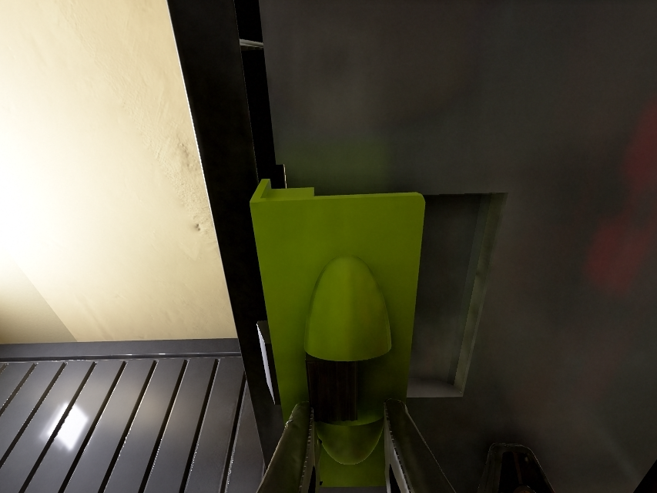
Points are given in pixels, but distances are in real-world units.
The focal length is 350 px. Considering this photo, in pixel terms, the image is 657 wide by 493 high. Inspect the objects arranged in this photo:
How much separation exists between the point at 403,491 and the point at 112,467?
0.719 m

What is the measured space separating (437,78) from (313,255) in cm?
5.1

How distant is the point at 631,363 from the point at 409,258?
0.364ft

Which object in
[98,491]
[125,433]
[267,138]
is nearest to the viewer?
[267,138]

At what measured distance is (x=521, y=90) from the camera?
0.271ft

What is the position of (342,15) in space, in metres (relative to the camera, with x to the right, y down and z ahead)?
(0.003, -0.050, 0.076)

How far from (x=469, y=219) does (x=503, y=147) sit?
24 mm

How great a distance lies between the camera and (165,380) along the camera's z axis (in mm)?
698

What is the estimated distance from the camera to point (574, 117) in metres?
0.086

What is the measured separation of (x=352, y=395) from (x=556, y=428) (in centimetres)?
10.9

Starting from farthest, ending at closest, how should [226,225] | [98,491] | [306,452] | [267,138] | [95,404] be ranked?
[95,404] → [98,491] → [267,138] → [226,225] → [306,452]

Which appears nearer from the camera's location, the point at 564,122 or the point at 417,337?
the point at 564,122

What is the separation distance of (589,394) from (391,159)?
121 mm

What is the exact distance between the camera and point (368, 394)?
9.3 centimetres

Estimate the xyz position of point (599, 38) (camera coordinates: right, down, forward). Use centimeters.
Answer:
(6.0, -4.6, 7.8)

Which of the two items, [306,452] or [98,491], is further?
[98,491]

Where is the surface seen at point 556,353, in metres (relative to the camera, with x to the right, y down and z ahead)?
(0.080, 0.037, 0.123)

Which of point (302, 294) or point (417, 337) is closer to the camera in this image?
point (302, 294)

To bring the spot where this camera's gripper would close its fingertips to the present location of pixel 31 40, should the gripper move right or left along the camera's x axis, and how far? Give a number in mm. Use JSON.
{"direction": "left", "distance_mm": 387}

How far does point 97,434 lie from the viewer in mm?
623

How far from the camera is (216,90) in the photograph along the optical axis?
80 millimetres

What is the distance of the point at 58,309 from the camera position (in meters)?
0.753

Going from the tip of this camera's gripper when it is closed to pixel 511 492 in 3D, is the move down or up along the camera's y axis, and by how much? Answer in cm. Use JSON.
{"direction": "down", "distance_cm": 4.5}

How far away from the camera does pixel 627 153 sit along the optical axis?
0.294ft

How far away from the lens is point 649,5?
0.245 feet

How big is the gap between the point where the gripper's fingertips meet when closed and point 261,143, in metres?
0.097

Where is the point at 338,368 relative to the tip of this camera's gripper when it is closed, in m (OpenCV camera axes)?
(-0.003, -0.017, -0.012)
